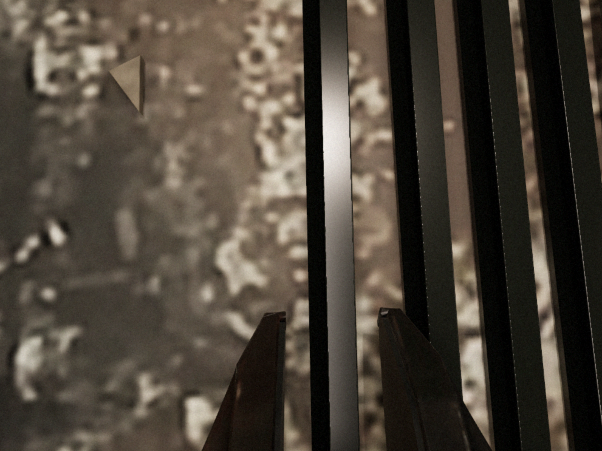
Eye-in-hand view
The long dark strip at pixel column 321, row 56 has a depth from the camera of 0.141 m.
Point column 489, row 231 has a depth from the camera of 0.142 m.
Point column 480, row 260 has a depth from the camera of 0.142 m.
